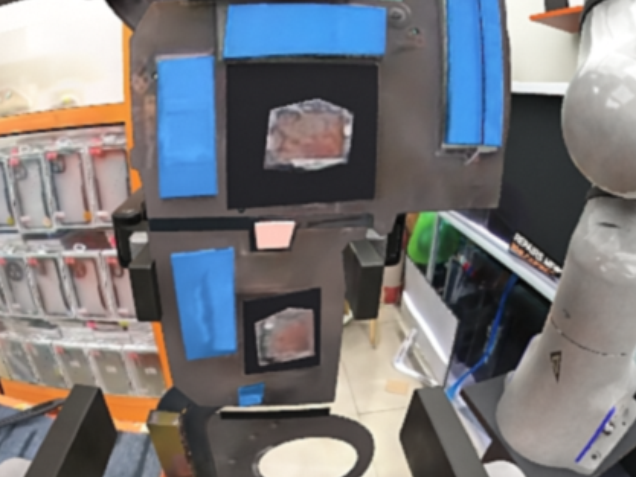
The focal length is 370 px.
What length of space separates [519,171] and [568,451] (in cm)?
86.5

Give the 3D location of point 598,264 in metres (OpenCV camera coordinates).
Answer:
(0.245, 0.029, 0.258)

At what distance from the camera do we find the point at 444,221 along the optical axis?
138.8 centimetres

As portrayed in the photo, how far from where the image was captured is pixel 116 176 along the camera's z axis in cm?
66.7

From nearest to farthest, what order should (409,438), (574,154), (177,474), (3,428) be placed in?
(409,438)
(177,474)
(574,154)
(3,428)

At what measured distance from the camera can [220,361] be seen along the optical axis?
0.130 meters

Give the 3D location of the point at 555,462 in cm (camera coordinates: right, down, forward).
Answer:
(26.1, 24.2, 29.1)

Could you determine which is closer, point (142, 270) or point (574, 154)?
point (142, 270)

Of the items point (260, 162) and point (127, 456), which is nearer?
point (260, 162)

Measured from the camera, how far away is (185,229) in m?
0.109

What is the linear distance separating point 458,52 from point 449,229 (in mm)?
1377

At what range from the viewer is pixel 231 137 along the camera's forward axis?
0.101 metres

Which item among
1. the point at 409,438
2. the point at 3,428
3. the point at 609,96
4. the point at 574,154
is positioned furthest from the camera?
the point at 3,428

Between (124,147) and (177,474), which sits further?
(124,147)

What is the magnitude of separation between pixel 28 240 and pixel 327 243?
90.6 centimetres

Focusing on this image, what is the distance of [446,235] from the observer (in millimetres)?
1413

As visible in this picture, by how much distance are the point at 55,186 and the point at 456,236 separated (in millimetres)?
1307

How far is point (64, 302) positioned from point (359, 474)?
2.822 feet

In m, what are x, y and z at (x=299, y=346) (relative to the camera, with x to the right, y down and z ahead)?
(-0.006, 0.039, 0.131)

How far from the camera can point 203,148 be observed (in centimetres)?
9.9

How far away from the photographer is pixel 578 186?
74.5 cm

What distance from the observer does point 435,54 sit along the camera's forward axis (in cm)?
10.1

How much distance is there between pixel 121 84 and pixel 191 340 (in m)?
0.704
